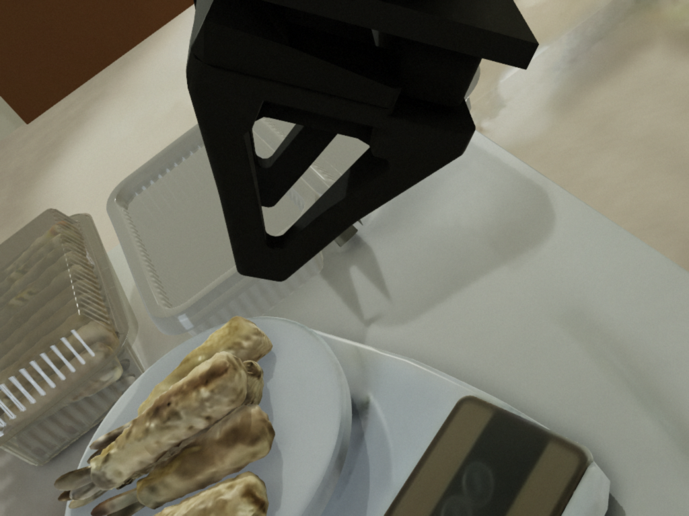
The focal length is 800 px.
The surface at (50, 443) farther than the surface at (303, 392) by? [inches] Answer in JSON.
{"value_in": 4.2}
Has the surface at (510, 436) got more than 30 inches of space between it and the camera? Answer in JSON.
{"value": false}
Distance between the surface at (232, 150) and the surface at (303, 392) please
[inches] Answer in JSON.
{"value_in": 7.2}
